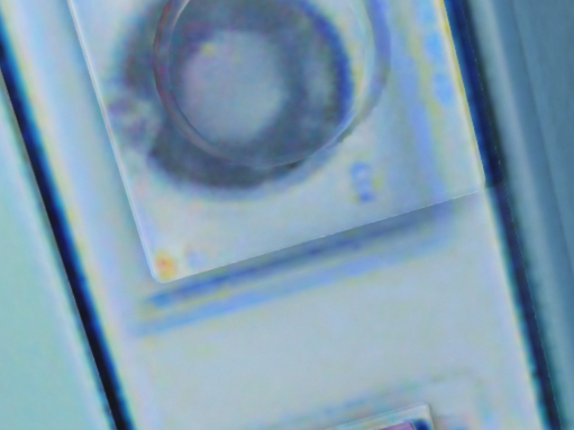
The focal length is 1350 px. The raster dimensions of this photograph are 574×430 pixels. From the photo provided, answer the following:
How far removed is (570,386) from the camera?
0.670 feet

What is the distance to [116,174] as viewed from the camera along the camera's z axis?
188 millimetres

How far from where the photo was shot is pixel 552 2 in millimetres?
203

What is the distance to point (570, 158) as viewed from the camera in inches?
8.06

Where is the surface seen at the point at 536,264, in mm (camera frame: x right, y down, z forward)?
(36, 7, 199)

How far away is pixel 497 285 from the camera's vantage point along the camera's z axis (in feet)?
0.651

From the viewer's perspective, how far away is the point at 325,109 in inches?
7.10

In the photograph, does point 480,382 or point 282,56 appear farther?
point 480,382

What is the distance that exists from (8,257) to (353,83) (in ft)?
0.187

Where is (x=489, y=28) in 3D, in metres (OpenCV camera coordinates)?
(0.028, -0.026, 0.190)

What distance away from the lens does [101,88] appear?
0.180 metres

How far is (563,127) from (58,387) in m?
0.084

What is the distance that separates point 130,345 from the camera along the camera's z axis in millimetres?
194

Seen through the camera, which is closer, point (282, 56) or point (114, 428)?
point (282, 56)

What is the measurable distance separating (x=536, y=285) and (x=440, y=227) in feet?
0.056

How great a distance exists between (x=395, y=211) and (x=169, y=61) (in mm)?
39

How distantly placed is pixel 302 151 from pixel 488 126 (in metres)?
0.029

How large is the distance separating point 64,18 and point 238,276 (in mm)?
44

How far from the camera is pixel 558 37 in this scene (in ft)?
0.671

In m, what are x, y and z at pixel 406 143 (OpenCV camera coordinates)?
(0.016, -0.010, 0.187)
